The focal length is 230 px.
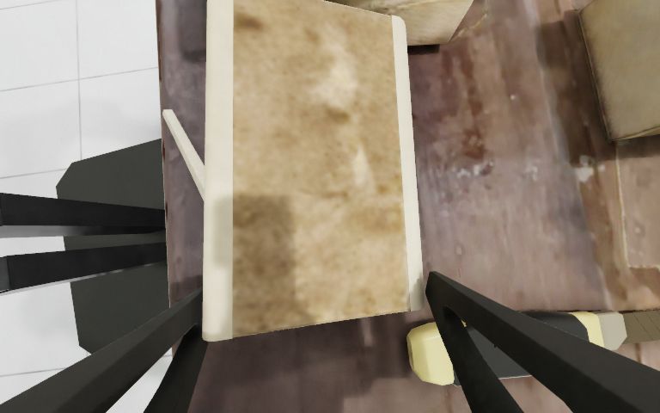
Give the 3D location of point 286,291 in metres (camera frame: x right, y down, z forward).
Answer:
(-0.017, 0.034, 0.091)

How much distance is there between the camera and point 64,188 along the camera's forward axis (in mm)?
700

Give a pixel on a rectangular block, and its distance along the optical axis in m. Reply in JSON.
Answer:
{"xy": [303, 221], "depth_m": 0.095}

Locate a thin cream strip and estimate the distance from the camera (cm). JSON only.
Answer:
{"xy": [198, 174], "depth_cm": 16.0}

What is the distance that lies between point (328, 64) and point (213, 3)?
52 millimetres

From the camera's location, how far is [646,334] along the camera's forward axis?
5.59 inches

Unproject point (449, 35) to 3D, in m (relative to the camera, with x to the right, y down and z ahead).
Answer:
(0.079, -0.114, 0.151)

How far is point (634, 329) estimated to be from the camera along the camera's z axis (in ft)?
0.466

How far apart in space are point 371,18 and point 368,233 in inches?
4.21

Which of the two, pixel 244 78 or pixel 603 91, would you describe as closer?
pixel 244 78

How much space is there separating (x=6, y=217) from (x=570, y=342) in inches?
23.69

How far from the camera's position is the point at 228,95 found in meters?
0.092

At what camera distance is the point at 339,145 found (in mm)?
103

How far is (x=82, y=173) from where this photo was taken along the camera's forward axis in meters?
0.702

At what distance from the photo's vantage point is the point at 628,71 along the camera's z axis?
142 millimetres

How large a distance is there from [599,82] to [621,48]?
0.064ft

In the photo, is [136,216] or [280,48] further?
[136,216]

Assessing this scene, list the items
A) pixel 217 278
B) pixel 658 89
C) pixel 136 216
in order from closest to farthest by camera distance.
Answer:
pixel 217 278, pixel 658 89, pixel 136 216

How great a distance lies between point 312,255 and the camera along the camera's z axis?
9.5cm
